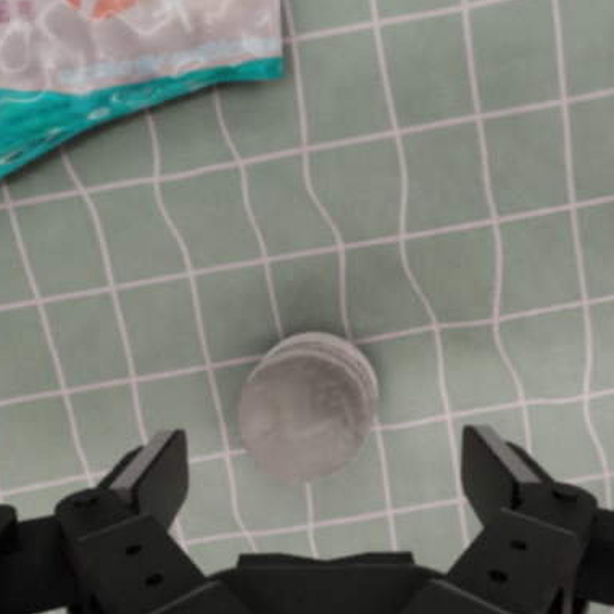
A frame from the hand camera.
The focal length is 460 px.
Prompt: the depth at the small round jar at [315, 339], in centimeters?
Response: Approximately 22.2 cm.

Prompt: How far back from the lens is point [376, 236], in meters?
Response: Approximately 0.232 m.

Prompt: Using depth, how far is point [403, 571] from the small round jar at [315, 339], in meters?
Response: Approximately 0.150 m.

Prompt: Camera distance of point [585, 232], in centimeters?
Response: Approximately 22.8 cm.

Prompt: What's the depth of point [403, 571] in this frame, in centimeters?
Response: Approximately 7.6 cm.

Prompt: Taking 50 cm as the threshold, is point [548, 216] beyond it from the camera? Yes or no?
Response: No.

